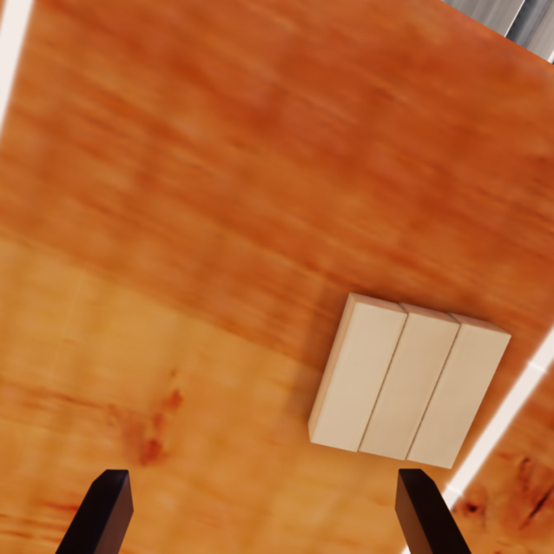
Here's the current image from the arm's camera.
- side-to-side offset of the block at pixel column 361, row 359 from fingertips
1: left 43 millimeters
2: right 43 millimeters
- 2: right 43 millimeters
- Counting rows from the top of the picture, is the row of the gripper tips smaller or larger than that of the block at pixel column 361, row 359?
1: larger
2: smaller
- 1: larger
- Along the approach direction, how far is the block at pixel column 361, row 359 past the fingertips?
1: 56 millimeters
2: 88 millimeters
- 1: 56 millimeters
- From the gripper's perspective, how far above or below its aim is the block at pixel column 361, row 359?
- up 17 millimeters
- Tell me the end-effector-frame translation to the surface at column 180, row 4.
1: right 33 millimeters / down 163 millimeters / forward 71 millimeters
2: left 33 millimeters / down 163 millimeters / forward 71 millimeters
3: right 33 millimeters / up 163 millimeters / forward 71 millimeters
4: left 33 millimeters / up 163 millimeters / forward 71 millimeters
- 4: left 33 millimeters / up 163 millimeters / forward 71 millimeters
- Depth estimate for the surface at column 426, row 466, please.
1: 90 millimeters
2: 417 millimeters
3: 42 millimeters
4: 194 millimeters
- 4: 194 millimeters
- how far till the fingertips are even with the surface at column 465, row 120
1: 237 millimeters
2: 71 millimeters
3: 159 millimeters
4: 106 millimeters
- 2: 71 millimeters
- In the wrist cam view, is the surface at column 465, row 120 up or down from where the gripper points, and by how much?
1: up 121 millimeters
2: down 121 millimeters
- 1: up 121 millimeters
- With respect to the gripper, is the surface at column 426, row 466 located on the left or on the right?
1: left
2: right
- 2: right
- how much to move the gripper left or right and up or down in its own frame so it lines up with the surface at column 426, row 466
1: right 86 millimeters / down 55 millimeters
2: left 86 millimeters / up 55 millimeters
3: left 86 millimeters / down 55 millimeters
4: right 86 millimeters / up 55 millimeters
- 1: right 86 millimeters / down 55 millimeters
